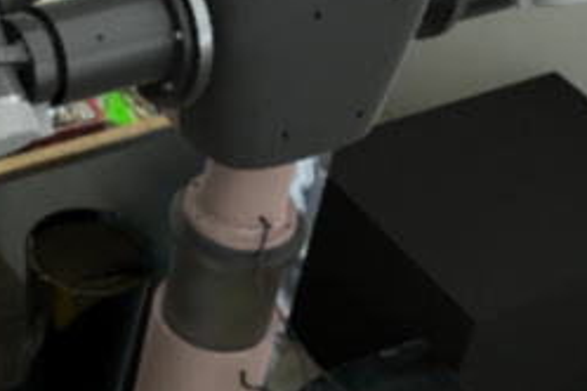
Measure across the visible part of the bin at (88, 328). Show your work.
Physical size ≈ 18.9 cm
Edges: (23, 303), (133, 333)
Apparent size = √((133 − 23)² + (333 − 303)²) = 114 px
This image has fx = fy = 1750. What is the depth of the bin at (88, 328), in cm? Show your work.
Distance from the camera = focal length × physical size ÷ apparent size = 1750 × 18.9 ÷ 114 = 290.1 cm
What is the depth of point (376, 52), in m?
1.855
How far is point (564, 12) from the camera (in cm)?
347.6
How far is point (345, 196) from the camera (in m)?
3.103
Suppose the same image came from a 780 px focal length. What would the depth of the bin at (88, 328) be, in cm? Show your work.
Distance from the camera = focal length × physical size ÷ apparent size = 780 × 18.9 ÷ 114 = 129.3 cm
